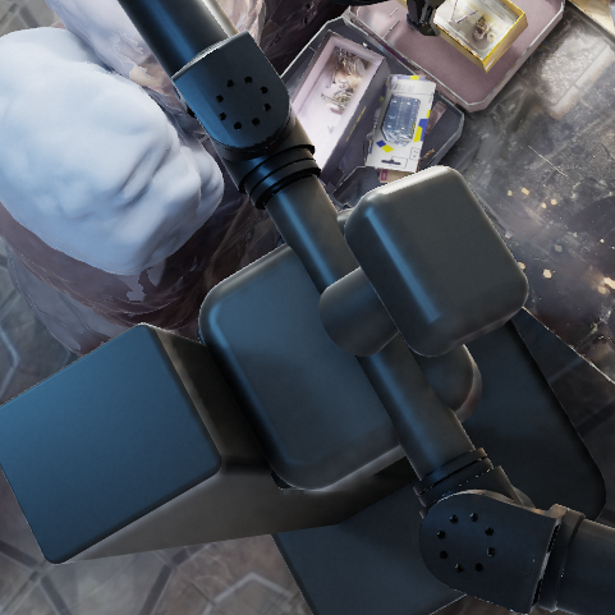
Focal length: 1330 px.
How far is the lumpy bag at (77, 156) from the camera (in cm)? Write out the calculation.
Actual span ~ 24.0 cm
Edge pixels: (19, 223), (140, 85)
Span in the image = sqrt((140 - 19)**2 + (223 - 85)**2) = 184 px
Distance = focal length * actual span / span in the image = 1330 * 24.0 / 184 = 173.5 cm
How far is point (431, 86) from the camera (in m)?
1.779
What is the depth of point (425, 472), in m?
1.234
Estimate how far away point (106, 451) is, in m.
1.149
